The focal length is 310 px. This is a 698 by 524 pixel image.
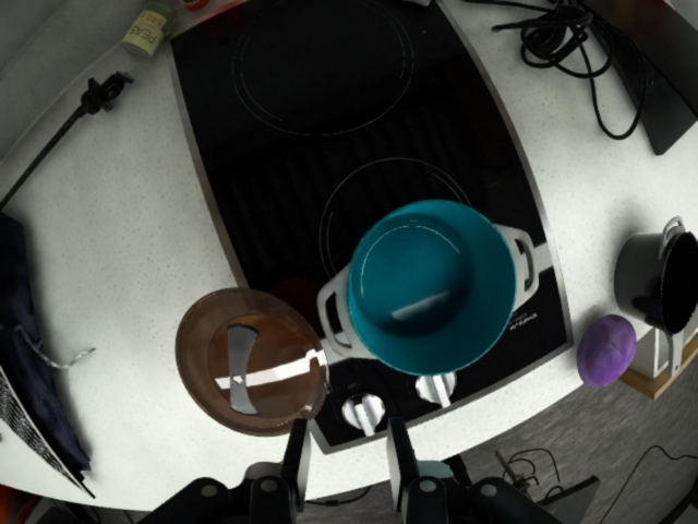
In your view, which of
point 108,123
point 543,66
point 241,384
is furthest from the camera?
point 108,123

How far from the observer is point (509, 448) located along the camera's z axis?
4.097 ft

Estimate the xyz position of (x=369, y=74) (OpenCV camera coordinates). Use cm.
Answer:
(1.9, -17.2, 24.8)

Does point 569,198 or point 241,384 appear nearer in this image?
point 241,384

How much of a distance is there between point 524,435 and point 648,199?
147.1 centimetres

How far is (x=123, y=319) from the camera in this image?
10.70 inches

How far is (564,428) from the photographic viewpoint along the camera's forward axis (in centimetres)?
124.9

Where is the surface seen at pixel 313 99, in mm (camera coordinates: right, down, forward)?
(-32, -145, 250)

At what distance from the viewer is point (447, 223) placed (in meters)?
0.25

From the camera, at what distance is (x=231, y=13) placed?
238mm

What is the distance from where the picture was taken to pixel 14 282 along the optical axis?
21.4 centimetres

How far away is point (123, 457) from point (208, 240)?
0.35 meters

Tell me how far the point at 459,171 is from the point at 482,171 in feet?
0.08

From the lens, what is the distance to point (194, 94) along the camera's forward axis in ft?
0.81

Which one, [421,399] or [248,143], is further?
[421,399]

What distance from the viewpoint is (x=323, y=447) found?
282 millimetres

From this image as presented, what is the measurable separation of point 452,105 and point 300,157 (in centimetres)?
14.8
